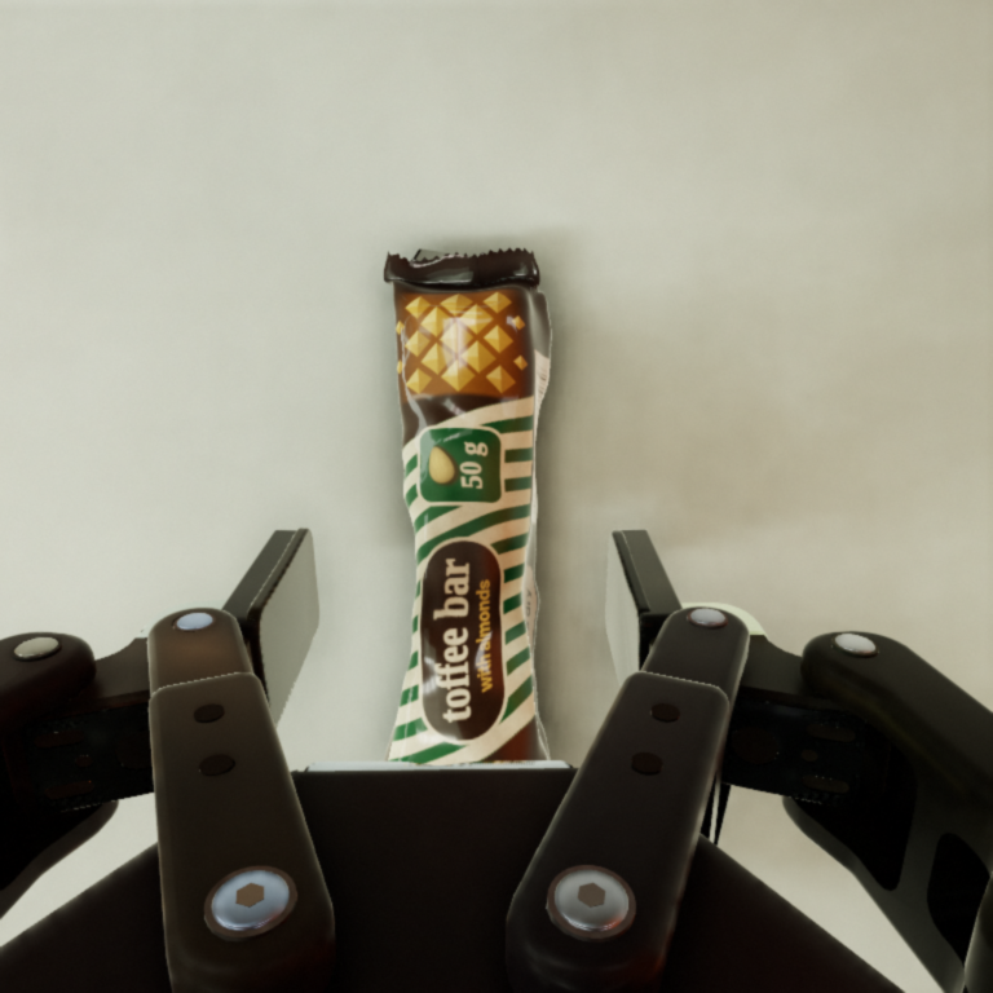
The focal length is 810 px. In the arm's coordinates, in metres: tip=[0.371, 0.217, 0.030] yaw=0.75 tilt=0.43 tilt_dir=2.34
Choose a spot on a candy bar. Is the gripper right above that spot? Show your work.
Candy bar: at (497, 305)
Going straight down, the gripper lands at: (468, 567)
Error right in the image ≈ 0.007 m
Error up in the image ≈ 0.053 m
Image right, in the arm's axes = (cos(yaw), sin(yaw)) = (cos(0.75), sin(0.75)) = (0.732, 0.682)
Image up, in the arm's axes = (-sin(yaw), cos(yaw)) = (-0.682, 0.732)
Move = error right × image right + error up × image up = 0.007 × (0.732, 0.682) + 0.053 × (-0.682, 0.732) = (-0.031, 0.044) m
Goal = tip + move = (0.371, 0.217) + (-0.031, 0.044) = (0.340, 0.261) m
Distance to move = √((-0.031)² + 0.044²) = 0.054 m
Lined up (within 0.02 m)? 0.054 ≥ 0.02, so no
